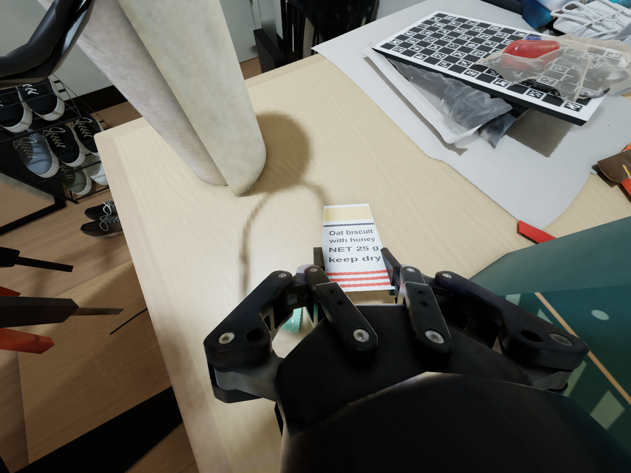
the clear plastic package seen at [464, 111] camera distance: 10.4 in
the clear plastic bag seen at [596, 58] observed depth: 9.4 in
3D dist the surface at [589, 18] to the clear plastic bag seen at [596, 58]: 7.9 in
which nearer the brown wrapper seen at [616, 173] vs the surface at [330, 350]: the surface at [330, 350]
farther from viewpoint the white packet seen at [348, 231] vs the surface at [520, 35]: the surface at [520, 35]
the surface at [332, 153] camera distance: 11.0 in
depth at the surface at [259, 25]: 54.5 in
